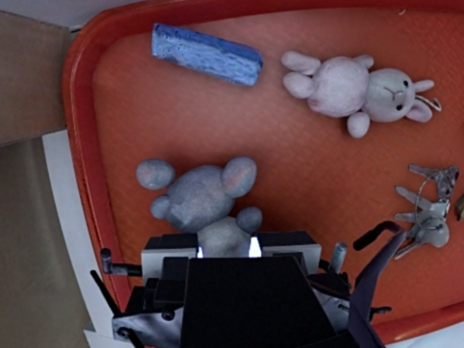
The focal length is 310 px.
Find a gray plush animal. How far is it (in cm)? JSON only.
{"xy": [194, 196], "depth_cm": 15.5}
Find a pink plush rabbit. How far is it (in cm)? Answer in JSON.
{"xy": [364, 91], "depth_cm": 16.8}
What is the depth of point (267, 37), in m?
0.19
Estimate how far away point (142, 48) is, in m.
0.20
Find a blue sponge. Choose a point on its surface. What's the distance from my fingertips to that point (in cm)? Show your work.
Where the fingertips would meet: at (223, 246), depth ≈ 16.9 cm
Blue sponge: at (216, 57), depth ≈ 16.8 cm
Ahead = object depth - fingertip depth = 16.8 - 16.9 = -0.1 cm
Right of the fingertips ≈ -0.4 cm
Down from the fingertips ≈ -10.7 cm
Distance = √(ahead² + right² + down²) = √((-0.1)² + (-0.4)² + (-10.7)²) = 10.7 cm
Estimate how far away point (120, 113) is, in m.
0.21
